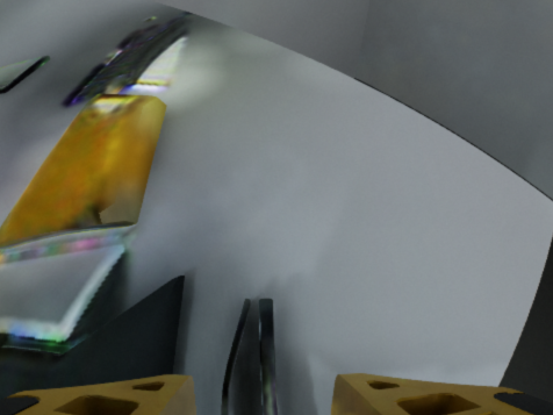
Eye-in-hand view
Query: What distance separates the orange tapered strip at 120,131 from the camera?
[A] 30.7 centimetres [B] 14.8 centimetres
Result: [B]
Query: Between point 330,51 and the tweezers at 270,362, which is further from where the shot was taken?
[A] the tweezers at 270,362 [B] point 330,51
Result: [B]
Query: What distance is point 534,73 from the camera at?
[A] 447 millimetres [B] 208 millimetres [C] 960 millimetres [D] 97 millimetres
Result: [C]
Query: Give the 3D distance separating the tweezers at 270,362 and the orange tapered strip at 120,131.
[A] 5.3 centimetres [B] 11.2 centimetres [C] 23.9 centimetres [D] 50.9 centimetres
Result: [B]
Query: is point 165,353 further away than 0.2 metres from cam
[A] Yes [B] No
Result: [B]
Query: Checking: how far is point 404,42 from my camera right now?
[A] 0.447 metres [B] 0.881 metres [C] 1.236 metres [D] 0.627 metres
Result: [C]
